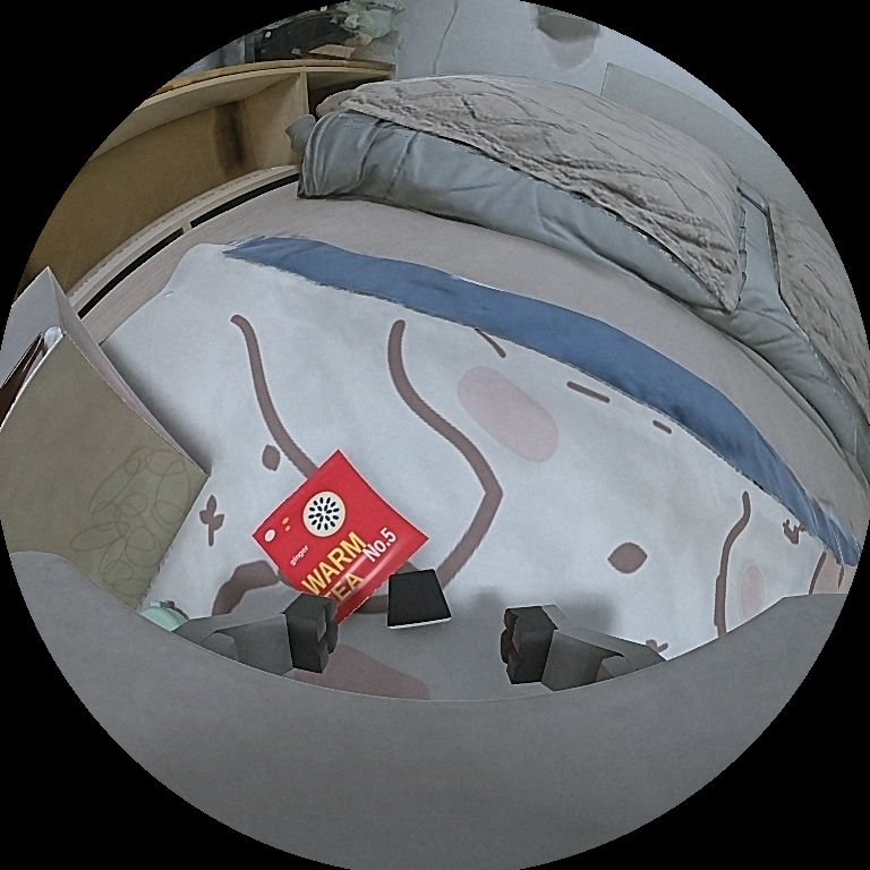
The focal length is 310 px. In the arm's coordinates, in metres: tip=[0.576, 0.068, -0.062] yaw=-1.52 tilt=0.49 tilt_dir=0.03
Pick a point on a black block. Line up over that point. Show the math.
Black block: pixel (412, 610)
Spot straight below the gripper: (419, 620)
Gap right in the picture ≈ -0.003 m
Gap up in the picture ≈ 0.004 m
Picture right, in the arm's axes = (cos(yaw), sin(yaw)) = (cos(-1.52), sin(-1.52)) = (0.051, -0.999)
Picture up, in the arm's axes = (-sin(yaw), cos(yaw)) = (0.999, 0.051)
Move = gap right × picture right + gap up × picture up = -0.003 × (0.051, -0.999) + 0.004 × (0.999, 0.051) = (0.004, 0.003) m
Goal = tip + move = (0.576, 0.068) + (0.004, 0.003) = (0.580, 0.071) m
Length of the move = √(0.004² + 0.003²) = 0.005 m
Lined up before the move (within 0.02 m)? 0.005 < 0.02, so yes
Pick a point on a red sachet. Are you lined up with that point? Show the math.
Red sachet: pixel (313, 526)
Spot straight below the gripper: (419, 620)
Gap right in the picture ≈ -0.055 m
Gap up in the picture ≈ 0.039 m
Picture right, in the arm's axes = (cos(yaw), sin(yaw)) = (cos(-1.52), sin(-1.52)) = (0.051, -0.999)
Picture up, in the arm's axes = (-sin(yaw), cos(yaw)) = (0.999, 0.051)
Move = gap right × picture right + gap up × picture up = -0.055 × (0.051, -0.999) + 0.039 × (0.999, 0.051) = (0.036, 0.057) m
Goal = tip + move = (0.576, 0.068) + (0.036, 0.057) = (0.612, 0.125) m
Length of the move = √(0.036² + 0.057²) = 0.067 m
Lined up (within 0.02 m)? 0.067 ≥ 0.02, so no
